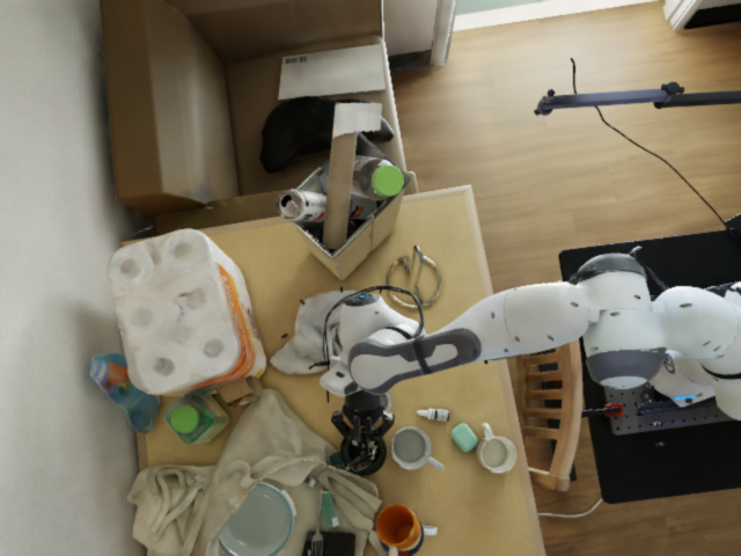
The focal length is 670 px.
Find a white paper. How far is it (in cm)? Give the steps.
Position in the image: (336, 65)
Edges: (280, 77), (383, 67)
Size in pixels = sqrt((383 - 280)^2 + (77 - 67)^2) = 103 px
Real size: about 31.7 cm
Distance from the camera = focal length * real size / size in pixels = 670 * 31.7 / 103 = 206.2 cm
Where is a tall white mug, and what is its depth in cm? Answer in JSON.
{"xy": [419, 453], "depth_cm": 155.1}
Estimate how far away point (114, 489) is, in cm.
144.2
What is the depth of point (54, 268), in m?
1.326
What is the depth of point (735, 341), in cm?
105.9
